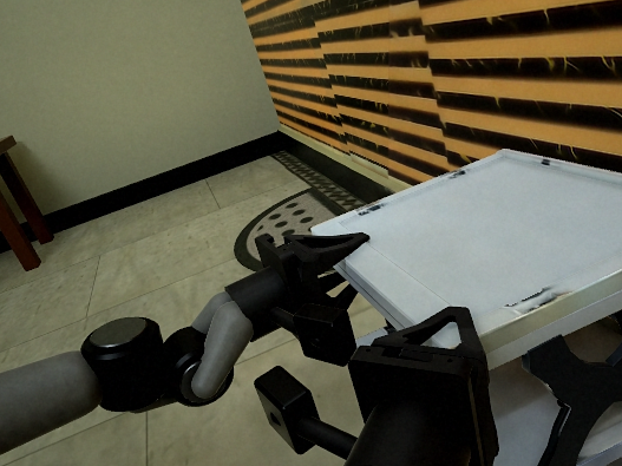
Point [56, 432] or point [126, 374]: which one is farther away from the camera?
point [56, 432]
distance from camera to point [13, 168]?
1.91 m
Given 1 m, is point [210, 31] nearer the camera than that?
no
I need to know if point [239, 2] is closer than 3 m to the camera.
yes
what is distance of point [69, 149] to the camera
2.05 m
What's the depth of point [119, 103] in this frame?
2.06 m
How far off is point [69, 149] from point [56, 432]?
1.48 m
